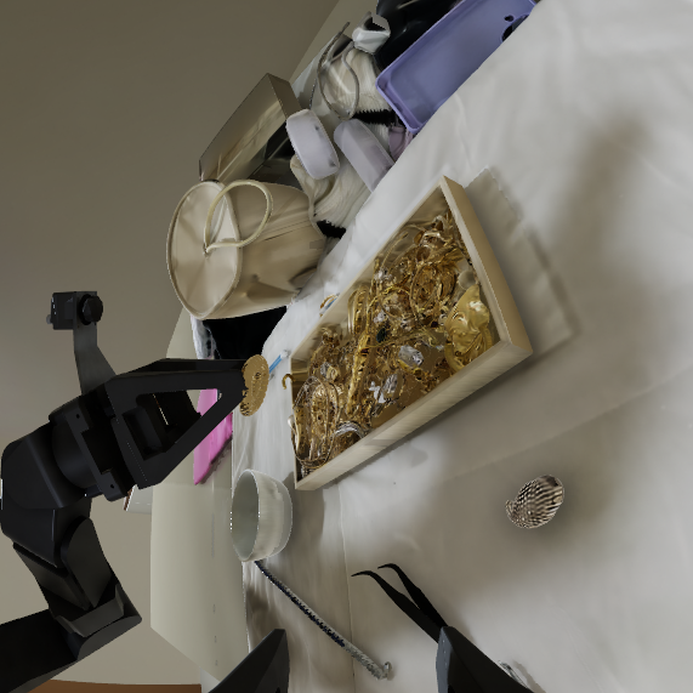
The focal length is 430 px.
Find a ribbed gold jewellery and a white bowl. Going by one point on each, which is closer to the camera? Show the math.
Ribbed gold jewellery: at (256, 388), depth ≈ 26.9 cm
White bowl: at (273, 520), depth ≈ 35.4 cm
Comparison: 26.9 < 35.4
Closer to the camera: ribbed gold jewellery
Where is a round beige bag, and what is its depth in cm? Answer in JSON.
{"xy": [251, 223], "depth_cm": 37.9}
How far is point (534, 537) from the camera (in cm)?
16.5
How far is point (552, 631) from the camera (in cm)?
14.6
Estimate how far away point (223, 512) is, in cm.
69.4
